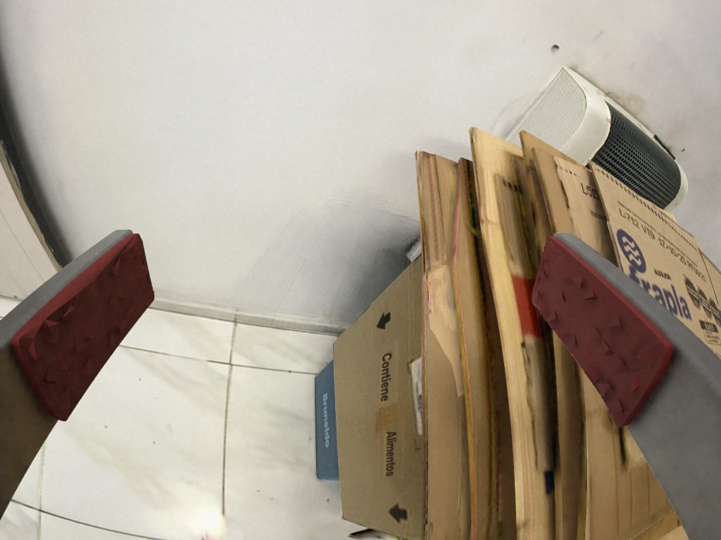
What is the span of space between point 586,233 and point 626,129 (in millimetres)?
258

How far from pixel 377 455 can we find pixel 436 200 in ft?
1.261

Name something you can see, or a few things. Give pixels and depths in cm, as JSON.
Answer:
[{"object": "flat carton", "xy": [443, 418], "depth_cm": 26.0}]

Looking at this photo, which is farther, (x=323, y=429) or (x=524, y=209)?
(x=323, y=429)

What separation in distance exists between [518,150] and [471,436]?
0.299 m

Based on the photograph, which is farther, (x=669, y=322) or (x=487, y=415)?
(x=487, y=415)

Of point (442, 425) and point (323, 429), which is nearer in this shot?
point (442, 425)

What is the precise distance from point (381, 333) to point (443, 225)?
27.5 centimetres

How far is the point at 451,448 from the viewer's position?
251mm

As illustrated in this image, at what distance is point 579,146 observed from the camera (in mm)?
384

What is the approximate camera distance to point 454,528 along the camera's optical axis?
22.3cm

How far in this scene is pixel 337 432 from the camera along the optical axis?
67.4cm

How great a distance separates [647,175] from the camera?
0.418 m

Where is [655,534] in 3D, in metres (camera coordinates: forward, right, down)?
(0.195, 0.277, 0.248)

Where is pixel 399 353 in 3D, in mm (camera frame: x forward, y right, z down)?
(503, 55, 118)

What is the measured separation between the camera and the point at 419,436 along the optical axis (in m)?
0.410

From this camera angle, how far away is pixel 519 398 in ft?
0.766

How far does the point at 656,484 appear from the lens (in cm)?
18.9
